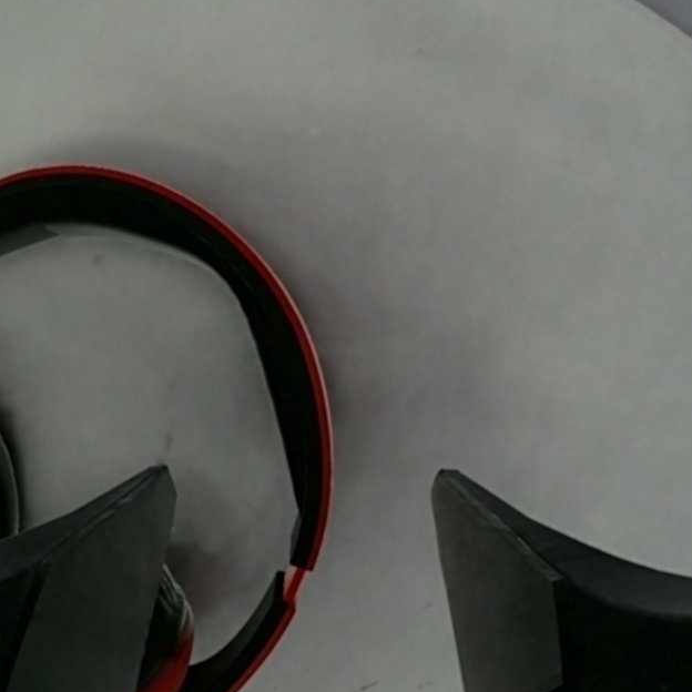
Q1. Distance of pixel [431, 0] from camera < 9 centimetres?
A1. no

Q2. How far from pixel [551, 606] is pixel [277, 648]?
A2. 16.8 centimetres

Q3. What's the depth to pixel [655, 368]?
A3. 18.5 centimetres

Q4. is pixel [613, 47] closer than 9 centimetres to the camera
A4. no

